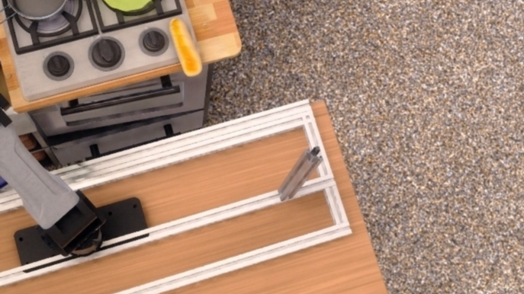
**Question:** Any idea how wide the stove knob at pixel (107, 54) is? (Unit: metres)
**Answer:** 0.05 m

